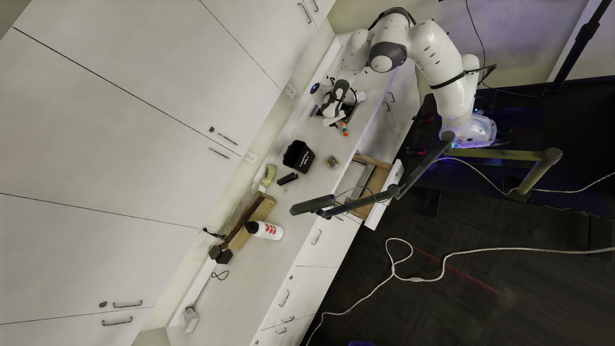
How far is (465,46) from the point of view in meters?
1.265

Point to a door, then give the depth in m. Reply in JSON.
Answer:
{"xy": [109, 146], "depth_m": 0.705}

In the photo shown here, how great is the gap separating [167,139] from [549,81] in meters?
2.084

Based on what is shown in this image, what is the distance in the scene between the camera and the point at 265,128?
1502mm

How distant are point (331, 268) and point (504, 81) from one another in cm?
182.5

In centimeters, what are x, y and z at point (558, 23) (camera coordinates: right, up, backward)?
(120.4, 71.5, -96.2)

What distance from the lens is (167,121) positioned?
0.801 meters

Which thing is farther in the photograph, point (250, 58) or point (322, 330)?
point (322, 330)

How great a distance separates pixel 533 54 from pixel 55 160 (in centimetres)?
220.3

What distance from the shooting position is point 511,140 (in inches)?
35.89

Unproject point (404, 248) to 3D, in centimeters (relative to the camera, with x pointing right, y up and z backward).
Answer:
(80.5, -63.1, -166.7)

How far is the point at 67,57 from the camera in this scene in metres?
0.596

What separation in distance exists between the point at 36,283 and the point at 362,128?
1.569 metres

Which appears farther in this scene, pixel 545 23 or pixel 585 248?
pixel 585 248

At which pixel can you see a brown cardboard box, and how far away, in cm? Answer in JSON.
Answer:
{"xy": [259, 202], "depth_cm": 143.6}

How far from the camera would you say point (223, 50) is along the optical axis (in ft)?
2.826

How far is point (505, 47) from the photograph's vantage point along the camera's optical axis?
116.2 cm

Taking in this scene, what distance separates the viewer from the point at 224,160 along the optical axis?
1.018 meters

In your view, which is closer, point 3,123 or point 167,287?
point 3,123
